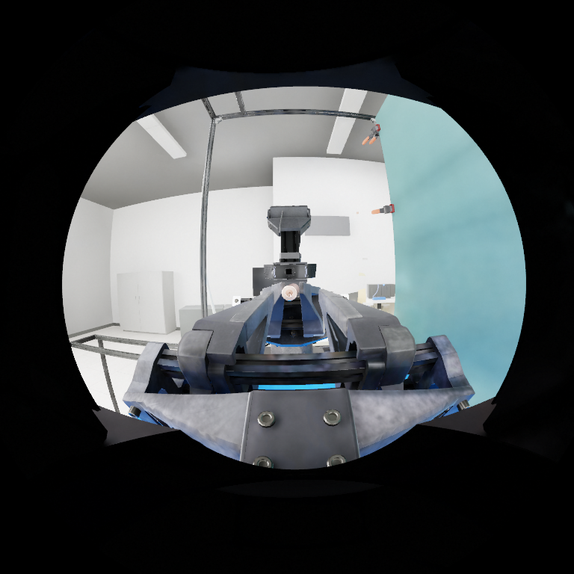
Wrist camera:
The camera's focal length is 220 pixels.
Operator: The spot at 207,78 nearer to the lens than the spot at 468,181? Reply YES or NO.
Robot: YES
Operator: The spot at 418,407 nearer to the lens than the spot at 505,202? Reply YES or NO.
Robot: YES
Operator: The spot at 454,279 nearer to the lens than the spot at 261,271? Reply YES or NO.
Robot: YES
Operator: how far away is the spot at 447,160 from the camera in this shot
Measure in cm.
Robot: 39.5 cm
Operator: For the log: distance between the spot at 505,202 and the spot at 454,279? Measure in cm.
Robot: 23.4 cm
